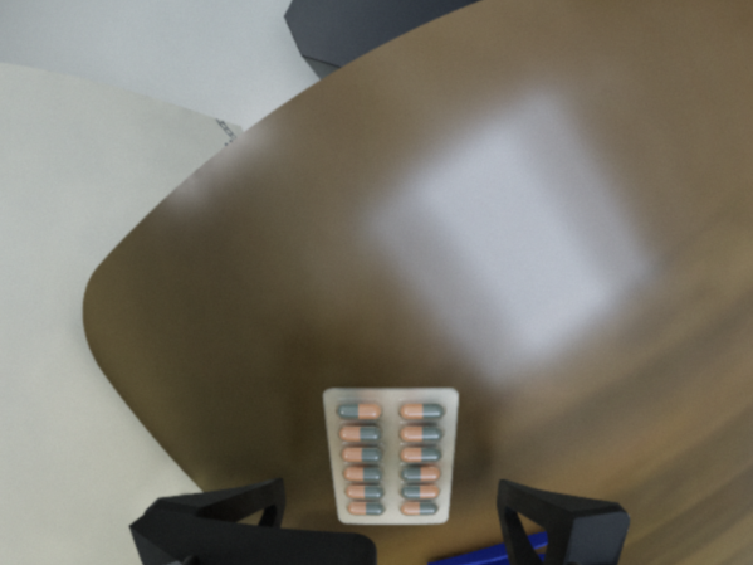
Operator: Could you estimate how far the blue tweezers near (474, 564) is from the fingertips of the gripper? Tell me briefly.
Robot: About 7.9 cm from the blue tweezers near (474, 564).
Operator: The spot at pixel (49, 140) is on the left or the right of the end effector? Answer in a sentence.
Robot: That's left.
Operator: Along the direction of approach, how far does the spot at pixel (128, 220) lie ahead of the tips? Answer in a sentence.
Robot: The spot at pixel (128, 220) is 8.6 cm ahead.
Operator: how far is the spot at pixel (128, 220) off the gripper centerline, left or right? Reply in plain English.
Robot: 19.2 cm to the left to line up with the spot at pixel (128, 220).
Operator: Camera distance of the spot at pixel (49, 140)? Answer in a sentence.
Robot: The spot at pixel (49, 140) sits about 17.2 cm away.
